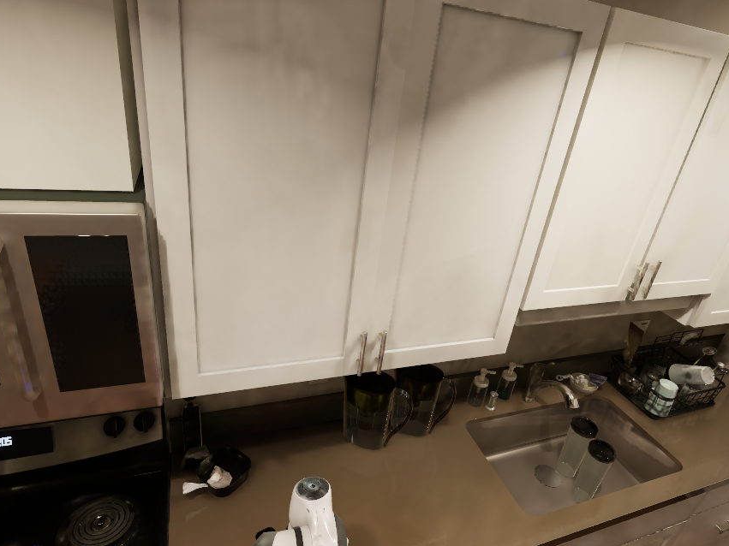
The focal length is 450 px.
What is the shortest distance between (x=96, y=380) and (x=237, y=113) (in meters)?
0.56

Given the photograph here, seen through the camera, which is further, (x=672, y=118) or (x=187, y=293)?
(x=672, y=118)

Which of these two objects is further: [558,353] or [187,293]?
[558,353]

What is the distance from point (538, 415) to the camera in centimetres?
185.4

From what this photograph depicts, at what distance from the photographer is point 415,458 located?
59.91 inches

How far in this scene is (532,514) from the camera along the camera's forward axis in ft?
5.31

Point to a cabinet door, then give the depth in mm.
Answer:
[237, 228], 915 mm

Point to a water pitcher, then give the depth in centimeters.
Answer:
[368, 413], 146.5 centimeters

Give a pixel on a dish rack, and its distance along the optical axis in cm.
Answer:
(679, 384), 197.2 cm

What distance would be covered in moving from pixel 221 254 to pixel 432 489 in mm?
1004

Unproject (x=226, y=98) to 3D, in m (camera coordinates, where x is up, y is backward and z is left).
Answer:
(0.304, -0.804, 0.239)

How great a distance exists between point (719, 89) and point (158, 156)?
4.473 feet

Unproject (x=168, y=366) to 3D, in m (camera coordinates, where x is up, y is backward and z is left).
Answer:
(-0.206, -1.018, 0.429)

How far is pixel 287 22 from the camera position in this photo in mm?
779

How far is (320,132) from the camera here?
88.0 cm

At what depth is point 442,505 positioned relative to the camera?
1.37 m

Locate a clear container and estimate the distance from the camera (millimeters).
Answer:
[586, 426], 1720 millimeters

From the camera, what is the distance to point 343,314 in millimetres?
1093

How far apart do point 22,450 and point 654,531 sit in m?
2.00

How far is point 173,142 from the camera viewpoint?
2.629ft

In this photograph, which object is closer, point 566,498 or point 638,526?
point 638,526
